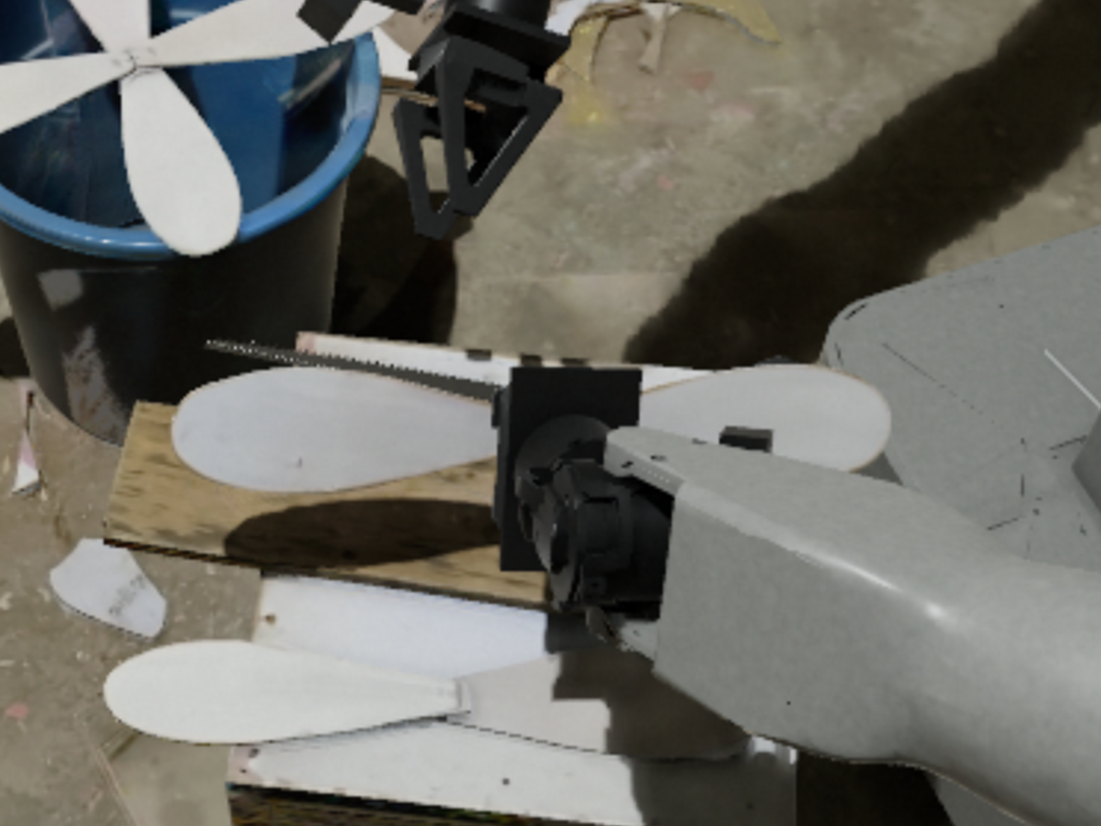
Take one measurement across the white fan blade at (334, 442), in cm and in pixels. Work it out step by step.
Physical size ≈ 6.5 cm
Endpoints: (334, 370), (334, 491)
Size in pixels = 491 - 370 = 121 px
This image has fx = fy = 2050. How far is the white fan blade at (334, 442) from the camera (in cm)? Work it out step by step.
Distance from the camera = focal length · physical size / size in pixels = 2050 · 6.5 / 121 = 110.1 cm
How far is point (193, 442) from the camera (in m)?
1.086
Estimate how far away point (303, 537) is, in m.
1.179
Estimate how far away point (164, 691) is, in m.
1.138
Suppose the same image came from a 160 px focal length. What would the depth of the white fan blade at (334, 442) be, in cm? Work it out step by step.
Distance from the camera = focal length · physical size / size in pixels = 160 · 6.5 / 121 = 8.6 cm
